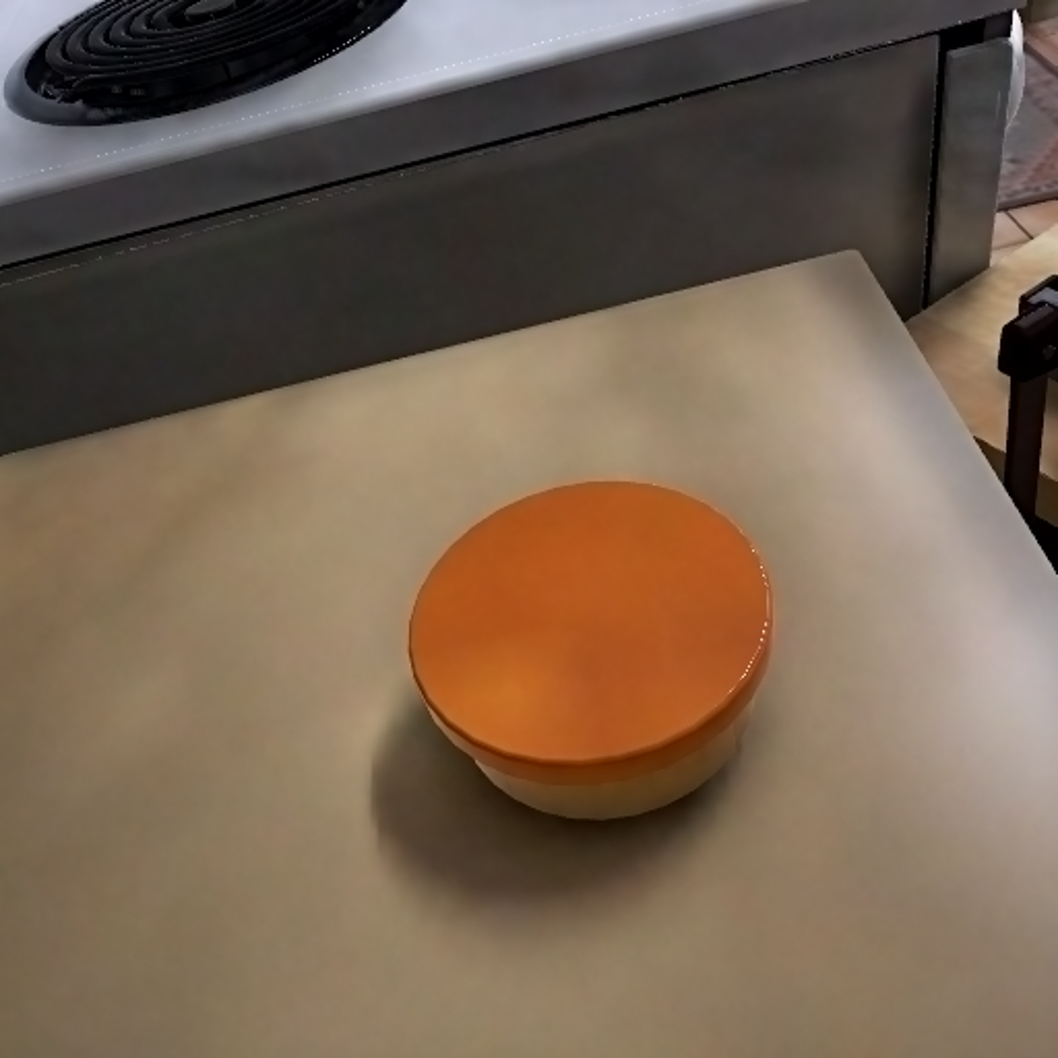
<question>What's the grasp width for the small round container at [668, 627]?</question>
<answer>approximately 0.076 meters</answer>
